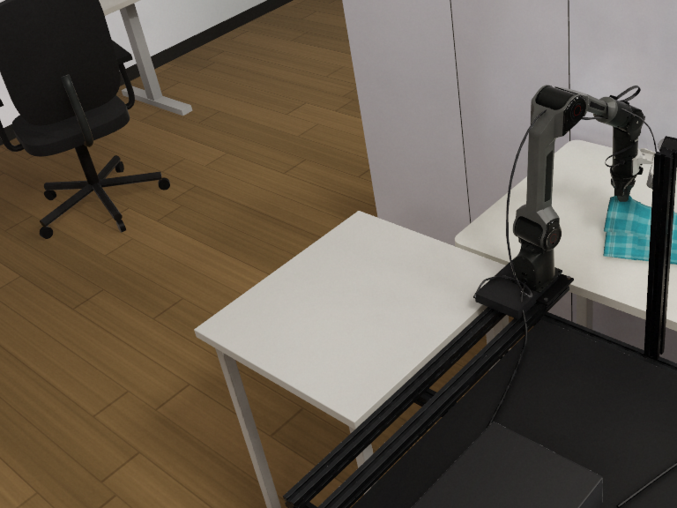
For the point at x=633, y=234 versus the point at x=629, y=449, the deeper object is the point at x=633, y=234.
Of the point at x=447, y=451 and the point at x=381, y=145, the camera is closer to the point at x=447, y=451.
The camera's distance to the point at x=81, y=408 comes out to 3.08 m.
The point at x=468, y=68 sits 2.72 m from the camera.
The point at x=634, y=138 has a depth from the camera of 1.98 m.
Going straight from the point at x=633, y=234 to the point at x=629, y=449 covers 0.67 m.
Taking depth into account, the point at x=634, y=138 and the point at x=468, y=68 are 0.85 m apart.
